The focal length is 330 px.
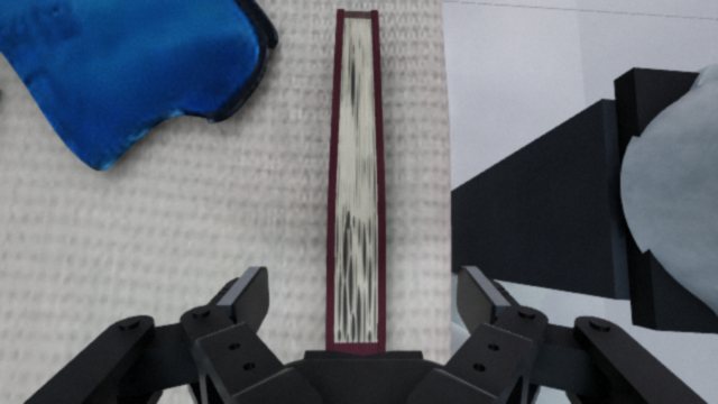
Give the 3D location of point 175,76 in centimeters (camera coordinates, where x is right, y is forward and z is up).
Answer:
(-11.1, 19.7, 7.6)

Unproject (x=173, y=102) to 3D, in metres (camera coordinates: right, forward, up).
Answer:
(-0.115, 0.201, 0.061)

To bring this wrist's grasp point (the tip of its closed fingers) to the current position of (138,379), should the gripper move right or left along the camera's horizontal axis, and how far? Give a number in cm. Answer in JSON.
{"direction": "left", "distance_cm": 6.5}

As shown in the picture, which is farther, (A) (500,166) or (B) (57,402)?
(A) (500,166)

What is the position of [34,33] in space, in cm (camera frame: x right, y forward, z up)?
(-20.0, 20.1, 10.4)

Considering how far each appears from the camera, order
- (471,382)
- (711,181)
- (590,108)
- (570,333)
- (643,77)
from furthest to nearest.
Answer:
(590,108) > (643,77) > (711,181) > (570,333) > (471,382)

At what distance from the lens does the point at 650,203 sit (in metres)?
0.20

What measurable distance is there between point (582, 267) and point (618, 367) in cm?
19.6

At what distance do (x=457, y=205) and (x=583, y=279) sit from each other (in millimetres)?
297

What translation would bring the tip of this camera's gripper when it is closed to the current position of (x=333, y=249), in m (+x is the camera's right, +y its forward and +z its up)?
(-0.016, 0.032, 0.010)

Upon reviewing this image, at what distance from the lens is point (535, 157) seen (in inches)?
12.37

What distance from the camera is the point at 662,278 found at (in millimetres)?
198

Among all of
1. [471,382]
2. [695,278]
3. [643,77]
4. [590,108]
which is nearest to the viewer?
[471,382]

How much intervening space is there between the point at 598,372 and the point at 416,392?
6.5 centimetres

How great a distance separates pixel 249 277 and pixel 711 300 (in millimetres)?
260

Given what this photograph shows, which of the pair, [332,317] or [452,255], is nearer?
[332,317]

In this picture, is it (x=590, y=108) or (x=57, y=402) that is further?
(x=590, y=108)

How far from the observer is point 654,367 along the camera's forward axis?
0.253 ft

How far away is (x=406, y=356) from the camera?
0.09 meters

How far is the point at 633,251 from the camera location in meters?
0.21

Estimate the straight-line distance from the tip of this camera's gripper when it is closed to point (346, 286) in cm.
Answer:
3.4

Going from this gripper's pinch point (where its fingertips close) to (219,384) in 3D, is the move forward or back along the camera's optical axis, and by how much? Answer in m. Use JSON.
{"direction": "back", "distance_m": 0.084}

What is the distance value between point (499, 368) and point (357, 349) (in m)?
0.12

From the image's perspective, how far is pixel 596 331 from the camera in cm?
9.2

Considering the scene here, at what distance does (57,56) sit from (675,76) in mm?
400

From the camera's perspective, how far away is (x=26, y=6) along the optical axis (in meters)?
0.20

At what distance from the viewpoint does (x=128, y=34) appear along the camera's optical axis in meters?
0.20
